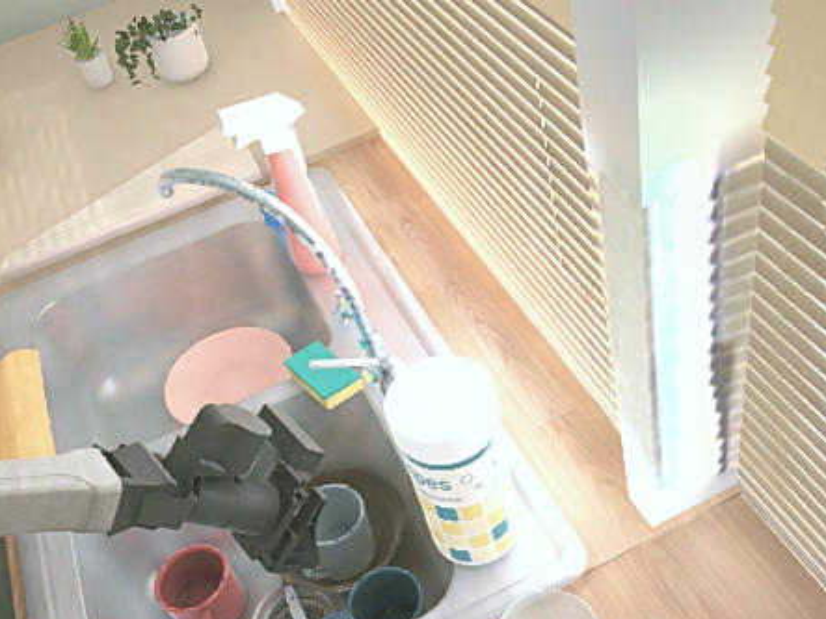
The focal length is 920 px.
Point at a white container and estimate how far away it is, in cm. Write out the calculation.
Pixel: (458, 415)
Edges: (411, 477), (503, 444)
Size in the image = √((503 - 411)² + (477 - 444)²) = 98 px
Real size ≈ 9.0 cm
Distance from the camera = focal length × real size / size in the image = 920 × 9.0 / 98 = 84.5 cm
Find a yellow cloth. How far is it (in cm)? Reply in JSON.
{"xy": [12, 432], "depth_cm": 117.6}
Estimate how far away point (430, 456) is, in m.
0.795
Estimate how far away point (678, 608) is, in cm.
87.6
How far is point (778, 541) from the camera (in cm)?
90.4
